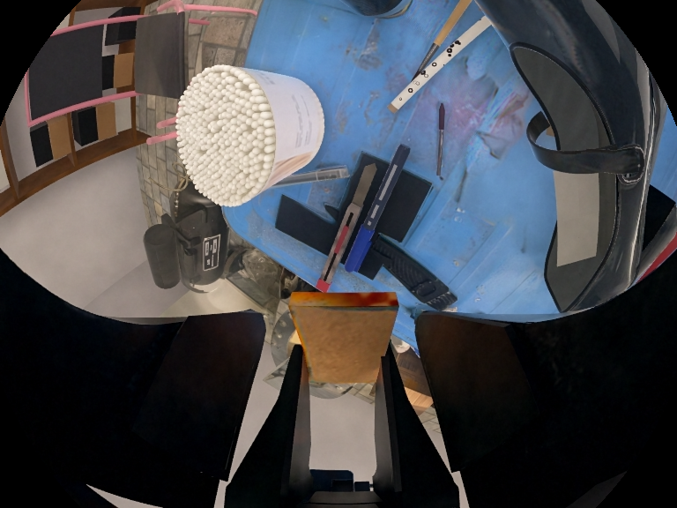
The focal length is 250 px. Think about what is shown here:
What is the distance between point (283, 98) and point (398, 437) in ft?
0.601

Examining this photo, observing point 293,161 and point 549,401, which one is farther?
point 293,161

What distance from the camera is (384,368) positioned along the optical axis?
97 mm

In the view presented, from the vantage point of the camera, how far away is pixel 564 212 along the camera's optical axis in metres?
0.119

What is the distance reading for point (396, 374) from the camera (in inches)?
3.74

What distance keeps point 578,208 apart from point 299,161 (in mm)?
207

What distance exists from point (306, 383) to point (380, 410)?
0.037 metres

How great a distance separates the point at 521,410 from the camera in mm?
31

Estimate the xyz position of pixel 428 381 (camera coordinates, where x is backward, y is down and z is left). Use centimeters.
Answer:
(-8.0, 4.7, -3.3)

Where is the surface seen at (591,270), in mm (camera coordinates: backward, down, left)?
(-125, 13, -202)

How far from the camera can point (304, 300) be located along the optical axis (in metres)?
0.089

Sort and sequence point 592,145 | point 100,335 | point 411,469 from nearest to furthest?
point 100,335 < point 411,469 < point 592,145

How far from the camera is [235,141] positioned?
133 mm

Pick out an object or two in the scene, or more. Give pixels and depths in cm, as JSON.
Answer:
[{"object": "paint brush", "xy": [440, 36], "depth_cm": 10.8}, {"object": "orange block", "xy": [339, 321], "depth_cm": 9.0}, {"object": "light grey rectangle", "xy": [570, 190], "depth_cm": 11.0}, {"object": "black brush", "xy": [426, 287], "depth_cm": 21.2}]

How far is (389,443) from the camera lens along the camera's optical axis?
75mm

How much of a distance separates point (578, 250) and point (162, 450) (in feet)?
0.782

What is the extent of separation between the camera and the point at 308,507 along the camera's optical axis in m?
0.075

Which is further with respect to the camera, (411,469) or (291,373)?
(291,373)
